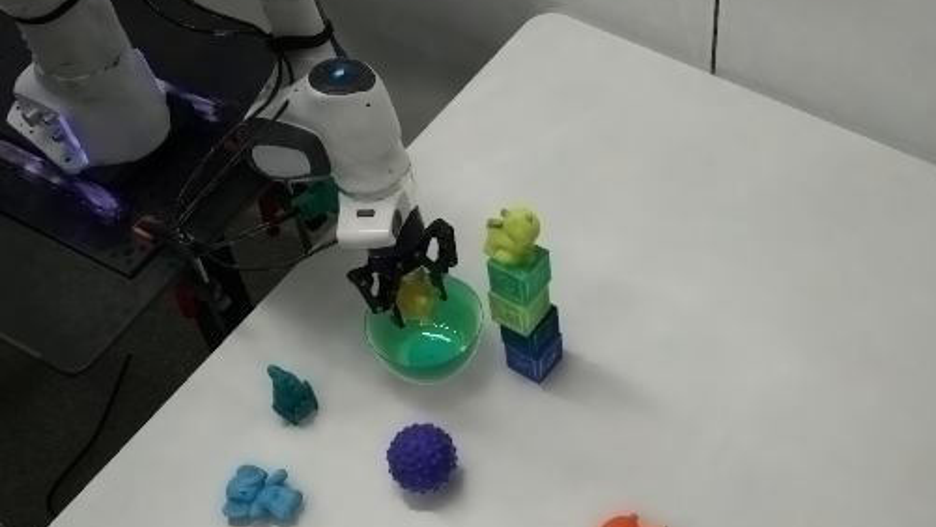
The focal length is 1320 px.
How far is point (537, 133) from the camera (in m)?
1.962
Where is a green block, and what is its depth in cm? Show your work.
Position in the image: (524, 281)
Opposite edges: (491, 288), (550, 270)
Size in the image = √((550 - 491)² + (288 - 270)²) = 62 px
Physical size ≈ 7.4 cm
Depth = focal length × physical size / size in the image = 1320 × 7.4 / 62 = 157.5 cm
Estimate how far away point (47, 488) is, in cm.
236.7
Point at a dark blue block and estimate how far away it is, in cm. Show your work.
Position in the image: (544, 339)
Opposite edges: (508, 345), (558, 325)
Size in the image = √((558 - 508)² + (345 - 325)²) = 54 px
Physical size ≈ 6.8 cm
Depth = focal length × physical size / size in the image = 1320 × 6.8 / 54 = 166.2 cm
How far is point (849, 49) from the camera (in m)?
1.845
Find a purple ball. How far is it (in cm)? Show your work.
Position in the image: (426, 470)
Opposite edges: (387, 458), (457, 458)
Size in the image = 457 - 387 = 70 px
Physical size ≈ 8.4 cm
Depth = focal length × physical size / size in the image = 1320 × 8.4 / 70 = 158.4 cm
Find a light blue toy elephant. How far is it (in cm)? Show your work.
Position in the image: (268, 498)
Opposite edges: (226, 489), (302, 497)
Size in the image = √((302 - 226)² + (497 - 489)²) = 76 px
Physical size ≈ 9.1 cm
Depth = focal length × physical size / size in the image = 1320 × 9.1 / 76 = 158.1 cm
